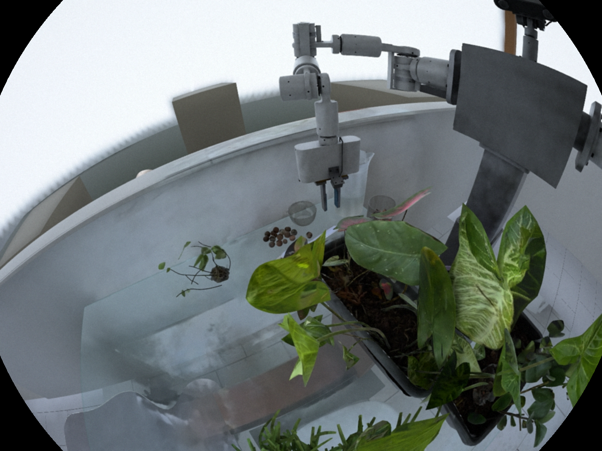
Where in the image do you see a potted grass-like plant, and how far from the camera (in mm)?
(273, 436), 188 mm

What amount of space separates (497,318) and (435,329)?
0.278ft

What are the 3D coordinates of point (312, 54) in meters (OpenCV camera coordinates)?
(0.033, -0.511, 0.539)

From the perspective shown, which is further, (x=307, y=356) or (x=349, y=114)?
(x=349, y=114)

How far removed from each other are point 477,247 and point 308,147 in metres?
0.41

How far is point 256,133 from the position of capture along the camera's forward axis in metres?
0.70

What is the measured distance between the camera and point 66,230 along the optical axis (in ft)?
1.38

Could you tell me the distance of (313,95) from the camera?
16.47 inches

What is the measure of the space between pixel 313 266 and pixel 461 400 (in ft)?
1.31

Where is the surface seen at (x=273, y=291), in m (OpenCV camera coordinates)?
(-0.034, 0.082, 0.273)

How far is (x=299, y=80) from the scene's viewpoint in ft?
1.30

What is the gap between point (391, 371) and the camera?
1.014 feet

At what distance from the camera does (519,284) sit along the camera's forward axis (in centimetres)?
11.5

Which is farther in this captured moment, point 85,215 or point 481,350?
point 85,215

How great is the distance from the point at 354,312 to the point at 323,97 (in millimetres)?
466

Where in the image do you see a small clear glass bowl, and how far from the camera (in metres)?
(297, 213), 0.848 metres

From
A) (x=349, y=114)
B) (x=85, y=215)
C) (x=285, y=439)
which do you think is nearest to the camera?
(x=285, y=439)

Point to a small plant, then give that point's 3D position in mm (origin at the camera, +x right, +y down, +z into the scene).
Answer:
(216, 273), at (-253, 145, 636)

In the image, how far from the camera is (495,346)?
138mm

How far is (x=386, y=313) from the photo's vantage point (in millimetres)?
439
